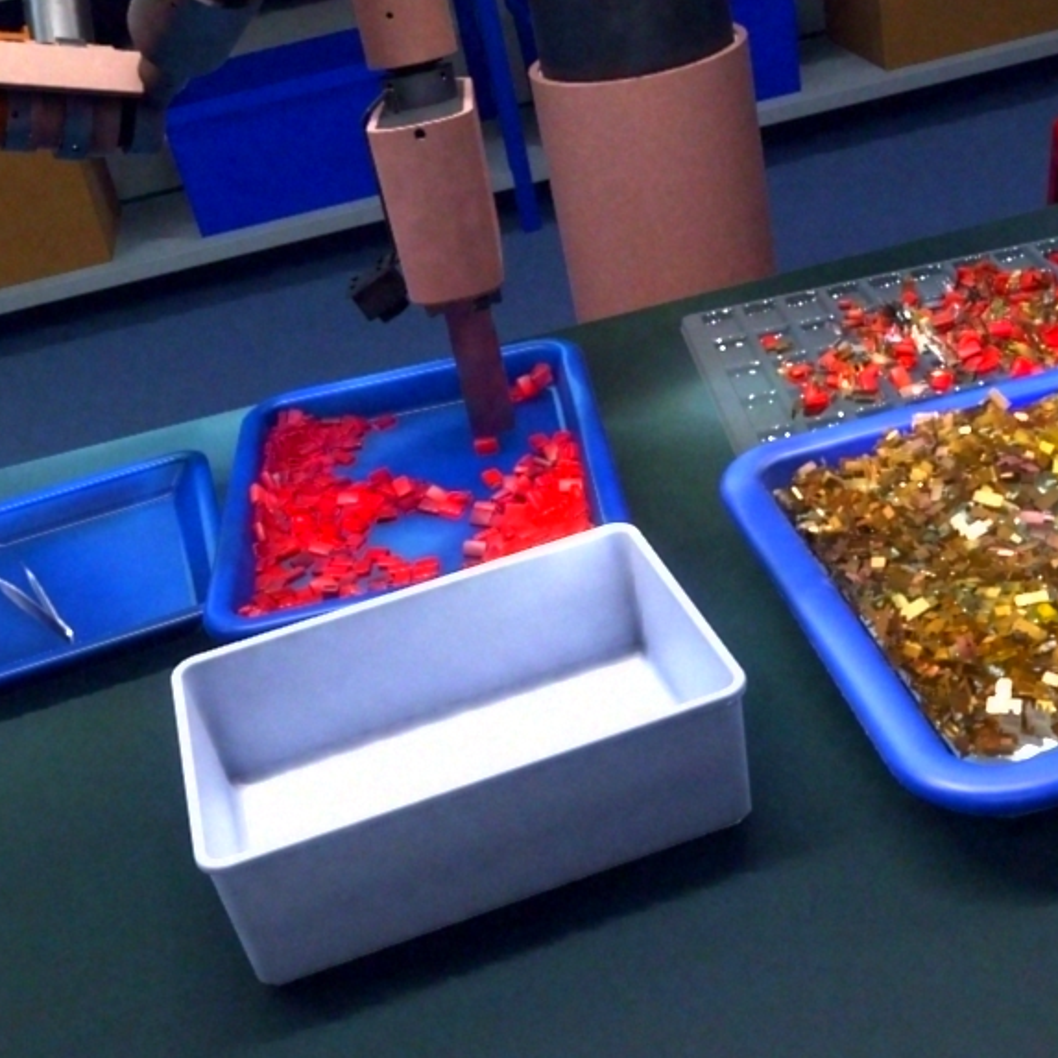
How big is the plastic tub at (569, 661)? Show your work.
Real size ≈ 19.1 cm
Opposite edges: (192, 836), (725, 648)
Size in pixels = √((725 − 192)² + (836 − 648)²) = 565 px
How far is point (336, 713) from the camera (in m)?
0.621
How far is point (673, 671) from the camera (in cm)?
60.6
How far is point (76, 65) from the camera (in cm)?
91.6
